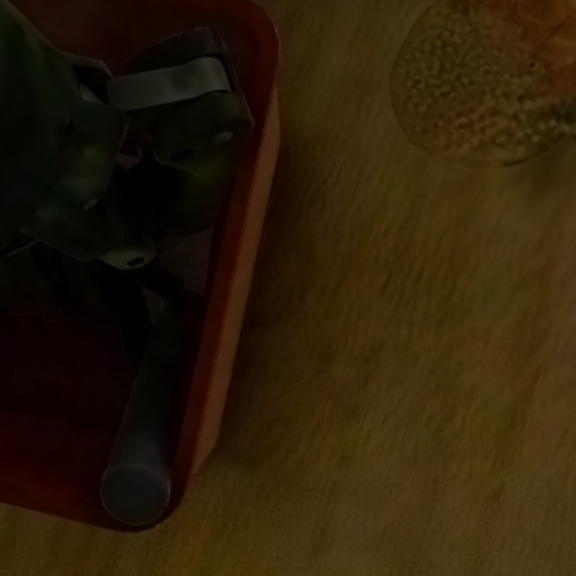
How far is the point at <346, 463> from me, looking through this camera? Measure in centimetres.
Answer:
41.7 centimeters
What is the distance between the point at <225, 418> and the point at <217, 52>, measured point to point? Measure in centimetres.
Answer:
13.8 centimeters
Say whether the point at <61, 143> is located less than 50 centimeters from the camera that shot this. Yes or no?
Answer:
Yes
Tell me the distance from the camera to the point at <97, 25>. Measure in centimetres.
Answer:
36.7 centimeters
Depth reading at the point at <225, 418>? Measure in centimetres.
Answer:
42.3 centimeters
